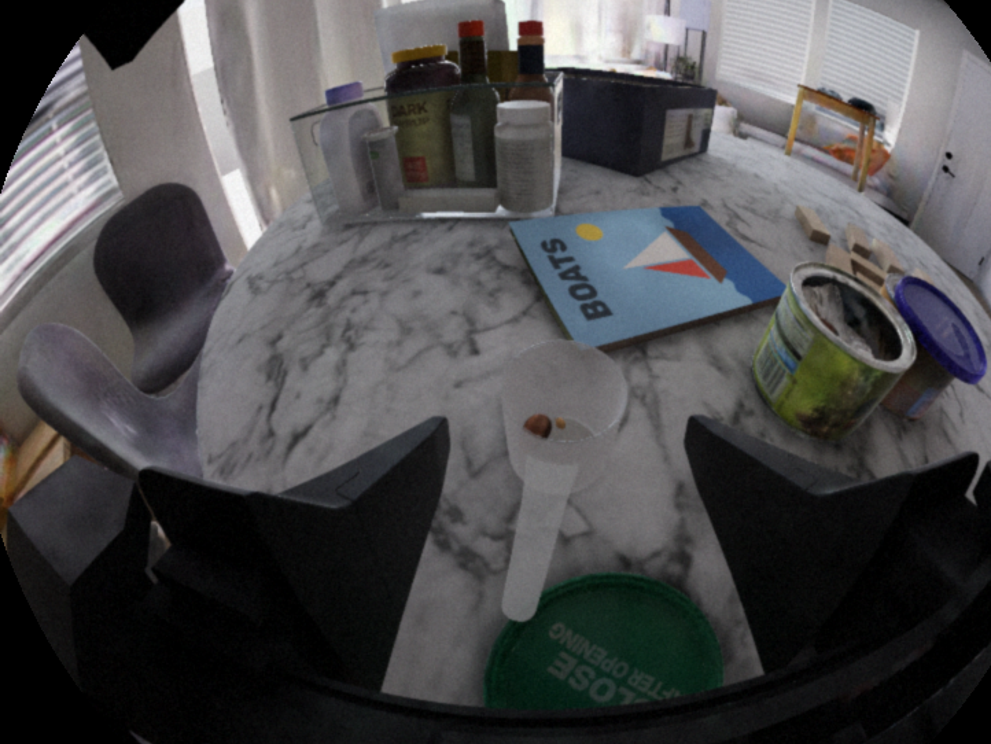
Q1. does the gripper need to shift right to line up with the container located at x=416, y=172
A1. nope

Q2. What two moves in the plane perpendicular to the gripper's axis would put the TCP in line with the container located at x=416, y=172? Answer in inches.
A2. left 4.6 inches, then up 4.5 inches

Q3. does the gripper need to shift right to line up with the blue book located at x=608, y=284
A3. yep

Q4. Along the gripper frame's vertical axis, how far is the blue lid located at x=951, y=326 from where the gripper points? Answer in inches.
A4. up 1.3 inches

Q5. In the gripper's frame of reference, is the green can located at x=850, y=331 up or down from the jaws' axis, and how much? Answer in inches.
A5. up 0.6 inches

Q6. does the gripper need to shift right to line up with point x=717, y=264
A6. yep

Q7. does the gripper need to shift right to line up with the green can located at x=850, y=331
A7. yep

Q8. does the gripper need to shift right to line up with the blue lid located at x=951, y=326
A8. yep

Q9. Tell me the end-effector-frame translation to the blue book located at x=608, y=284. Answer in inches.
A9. right 1.5 inches, then up 0.9 inches, then forward 6.0 inches

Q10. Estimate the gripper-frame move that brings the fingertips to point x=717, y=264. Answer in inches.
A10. right 5.1 inches, then up 1.5 inches, then forward 7.2 inches

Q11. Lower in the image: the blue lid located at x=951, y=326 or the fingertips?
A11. the fingertips

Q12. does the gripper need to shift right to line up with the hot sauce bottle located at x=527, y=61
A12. nope

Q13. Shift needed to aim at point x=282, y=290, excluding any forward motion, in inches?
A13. left 8.8 inches, then up 0.8 inches

